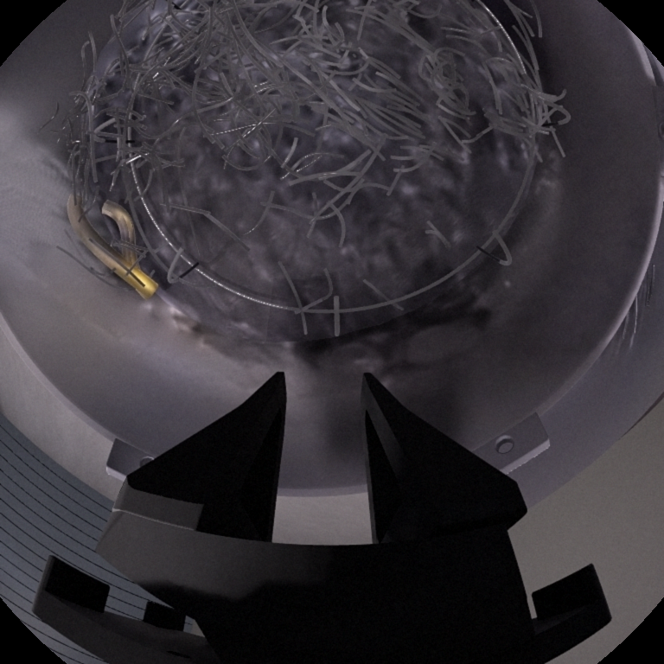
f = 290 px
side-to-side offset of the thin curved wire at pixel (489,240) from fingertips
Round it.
0.10 meters to the right
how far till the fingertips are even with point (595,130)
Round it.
0.05 meters
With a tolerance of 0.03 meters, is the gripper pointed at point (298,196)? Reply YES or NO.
NO
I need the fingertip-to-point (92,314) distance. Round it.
0.16 meters
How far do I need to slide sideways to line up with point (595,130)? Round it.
0.16 meters to the right
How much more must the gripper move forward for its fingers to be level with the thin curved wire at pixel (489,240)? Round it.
0.07 meters
